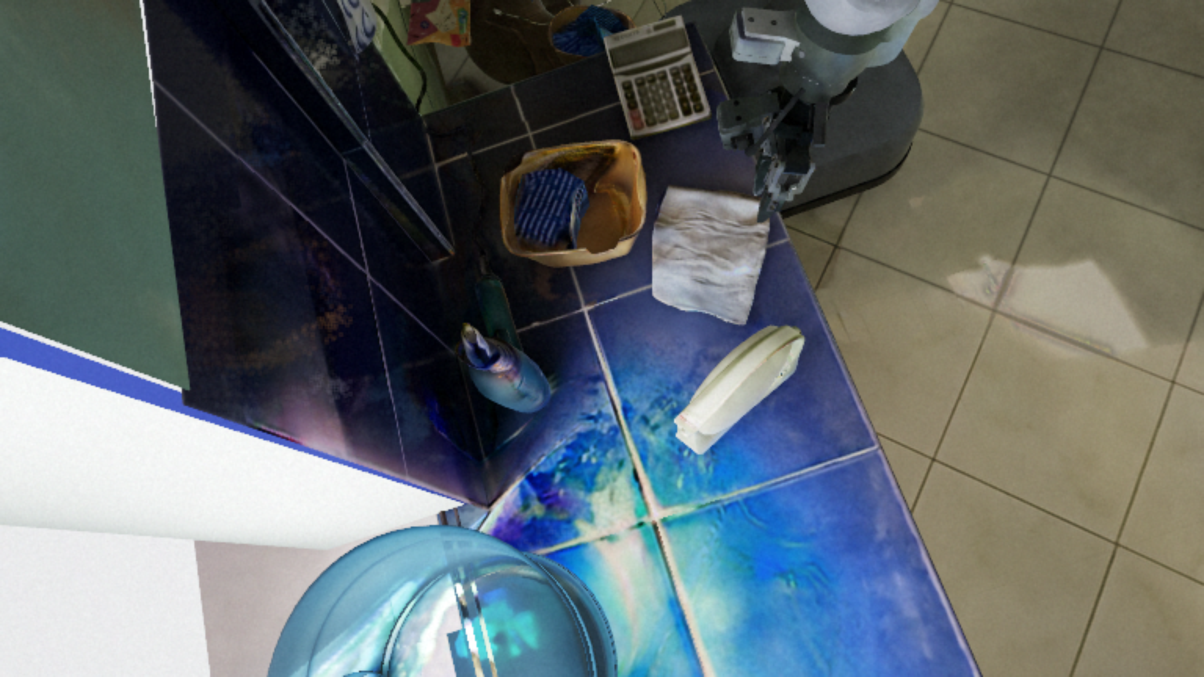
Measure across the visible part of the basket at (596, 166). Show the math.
Real size ~ 20.0 cm
Edges: (498, 211), (647, 197)
Size in the image = sqrt((647 - 498)**2 + (211 - 197)**2) = 150 px
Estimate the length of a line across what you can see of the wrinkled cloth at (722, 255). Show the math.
Real size ~ 15.4 cm
Edges: (652, 246), (763, 261)
Size in the image = sqrt((763 - 652)**2 + (261 - 246)**2) = 112 px
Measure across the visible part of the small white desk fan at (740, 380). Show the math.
Real size ~ 17.8 cm
Edges: (678, 436), (799, 329)
Size in the image = sqrt((799 - 678)**2 + (436 - 329)**2) = 162 px
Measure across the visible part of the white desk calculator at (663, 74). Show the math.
Real size ~ 12.1 cm
Edges: (617, 88), (695, 66)
Size in the image = sqrt((695 - 617)**2 + (88 - 66)**2) = 81 px
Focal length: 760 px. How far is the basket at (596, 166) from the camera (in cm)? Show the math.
Depth = focal length * real size / size in the image = 760 * 20.0 / 150 = 101.3 cm
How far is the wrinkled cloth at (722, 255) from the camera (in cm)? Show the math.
Depth = focal length * real size / size in the image = 760 * 15.4 / 112 = 104.5 cm
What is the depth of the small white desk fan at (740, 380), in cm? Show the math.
Depth = focal length * real size / size in the image = 760 * 17.8 / 162 = 83.5 cm
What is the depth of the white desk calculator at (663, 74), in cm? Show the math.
Depth = focal length * real size / size in the image = 760 * 12.1 / 81 = 113.5 cm
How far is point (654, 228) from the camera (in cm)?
107.4
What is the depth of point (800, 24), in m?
0.64
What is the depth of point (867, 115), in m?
1.74
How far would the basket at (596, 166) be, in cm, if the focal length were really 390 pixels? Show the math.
Depth = focal length * real size / size in the image = 390 * 20.0 / 150 = 52.0 cm
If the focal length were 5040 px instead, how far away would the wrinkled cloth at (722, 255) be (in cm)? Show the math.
Depth = focal length * real size / size in the image = 5040 * 15.4 / 112 = 693.0 cm
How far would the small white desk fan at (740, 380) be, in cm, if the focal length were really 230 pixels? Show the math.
Depth = focal length * real size / size in the image = 230 * 17.8 / 162 = 25.3 cm
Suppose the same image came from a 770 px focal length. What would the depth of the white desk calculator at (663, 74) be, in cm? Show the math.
Depth = focal length * real size / size in the image = 770 * 12.1 / 81 = 115.0 cm
